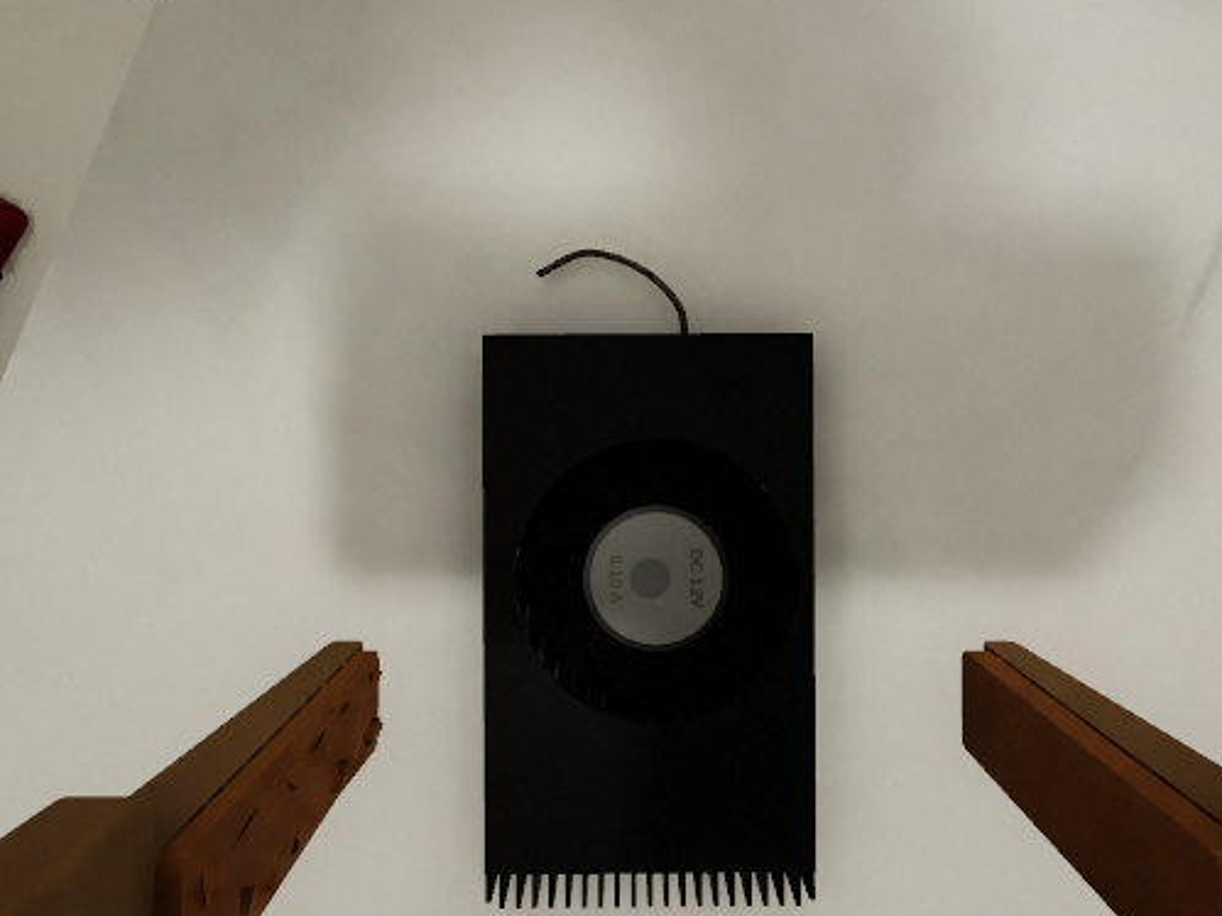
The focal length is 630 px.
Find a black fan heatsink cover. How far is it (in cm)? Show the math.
Position in the image: (606, 770)
Edges: (483, 579), (815, 579)
Span in the image = 815 − 483 = 332 px
Physical span ≈ 5.5 cm
Distance from the camera = focal length × physical span / span in the image = 630 × 5.5 / 332 = 10.4 cm
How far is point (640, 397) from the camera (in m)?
0.104
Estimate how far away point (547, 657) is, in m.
0.116
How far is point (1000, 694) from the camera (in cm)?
7.0
